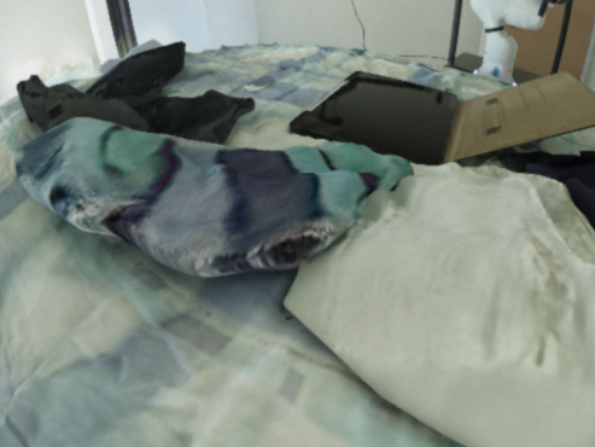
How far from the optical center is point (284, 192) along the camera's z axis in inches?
8.28

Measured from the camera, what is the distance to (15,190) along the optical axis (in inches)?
9.44

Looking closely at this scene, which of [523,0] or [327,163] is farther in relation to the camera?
[523,0]

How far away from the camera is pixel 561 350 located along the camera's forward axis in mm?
83

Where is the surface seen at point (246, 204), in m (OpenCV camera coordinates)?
(-0.036, -0.013, 0.204)

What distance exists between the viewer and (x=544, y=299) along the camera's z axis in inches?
4.00

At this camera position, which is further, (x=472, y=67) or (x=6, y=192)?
(x=472, y=67)

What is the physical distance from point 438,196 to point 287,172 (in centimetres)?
13.0

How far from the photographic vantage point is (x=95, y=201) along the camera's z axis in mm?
189

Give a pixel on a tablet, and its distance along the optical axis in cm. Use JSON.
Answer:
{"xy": [430, 114], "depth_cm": 42.5}

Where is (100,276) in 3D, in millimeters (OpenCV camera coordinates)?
(-160, 45, 198)

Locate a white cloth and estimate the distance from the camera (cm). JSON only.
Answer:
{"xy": [416, 303], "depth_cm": 14.1}

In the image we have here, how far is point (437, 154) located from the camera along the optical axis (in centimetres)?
34.9

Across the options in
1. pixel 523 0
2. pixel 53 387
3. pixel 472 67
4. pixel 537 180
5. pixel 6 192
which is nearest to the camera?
pixel 53 387

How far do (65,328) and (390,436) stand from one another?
217mm

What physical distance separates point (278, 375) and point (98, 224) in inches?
6.61

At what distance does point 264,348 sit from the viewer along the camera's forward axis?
0.558ft

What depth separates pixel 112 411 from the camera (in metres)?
0.117

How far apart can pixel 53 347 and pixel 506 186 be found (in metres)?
0.342
